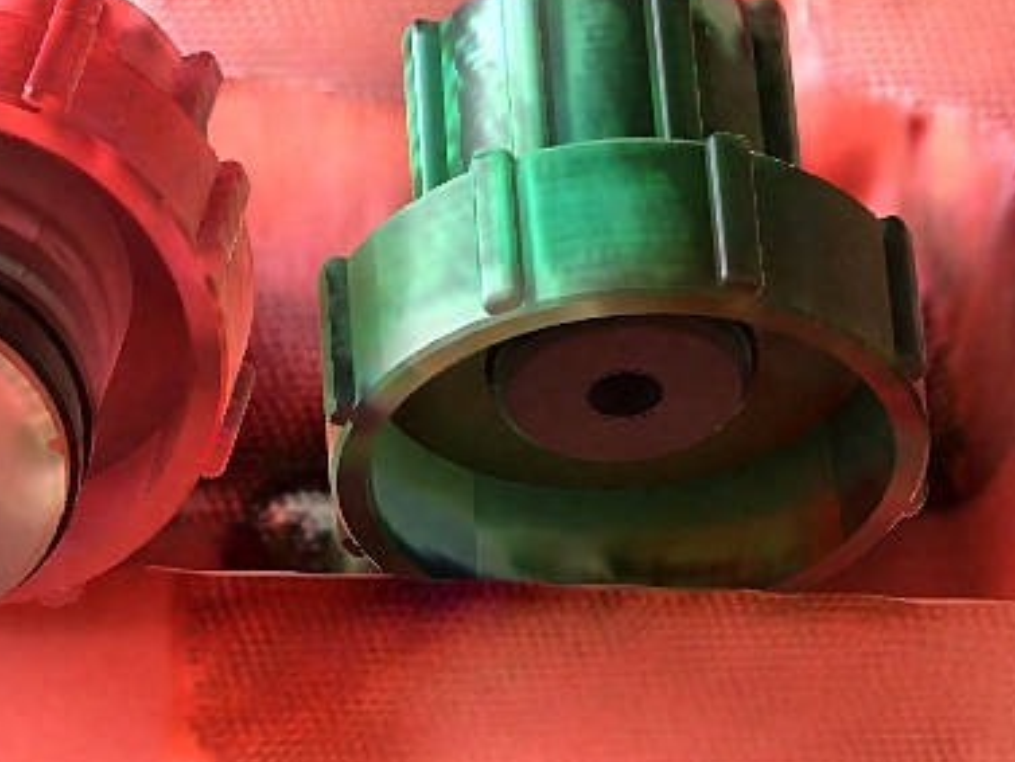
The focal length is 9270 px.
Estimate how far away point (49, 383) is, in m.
0.779
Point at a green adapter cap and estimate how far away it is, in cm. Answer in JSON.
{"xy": [755, 321], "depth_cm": 79.5}
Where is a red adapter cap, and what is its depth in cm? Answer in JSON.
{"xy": [60, 397], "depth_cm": 77.9}
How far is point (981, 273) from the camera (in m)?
0.847
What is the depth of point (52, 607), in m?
0.815
